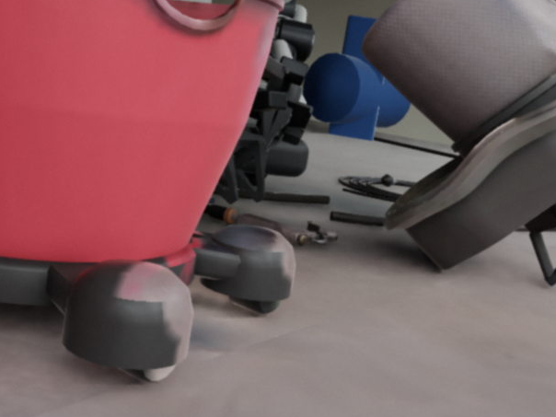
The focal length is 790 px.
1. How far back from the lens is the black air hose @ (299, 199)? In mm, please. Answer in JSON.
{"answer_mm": 1321}
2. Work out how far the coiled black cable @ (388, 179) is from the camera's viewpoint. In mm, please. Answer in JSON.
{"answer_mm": 1791}
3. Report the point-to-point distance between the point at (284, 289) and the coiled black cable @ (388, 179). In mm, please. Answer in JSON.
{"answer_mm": 1169}
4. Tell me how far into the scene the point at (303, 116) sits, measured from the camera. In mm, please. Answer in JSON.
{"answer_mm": 1209}
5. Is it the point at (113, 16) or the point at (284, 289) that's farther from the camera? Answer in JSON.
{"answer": "point at (284, 289)"}
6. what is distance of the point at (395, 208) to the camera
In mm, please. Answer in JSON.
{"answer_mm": 1063}
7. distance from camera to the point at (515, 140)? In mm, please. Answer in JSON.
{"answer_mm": 808}
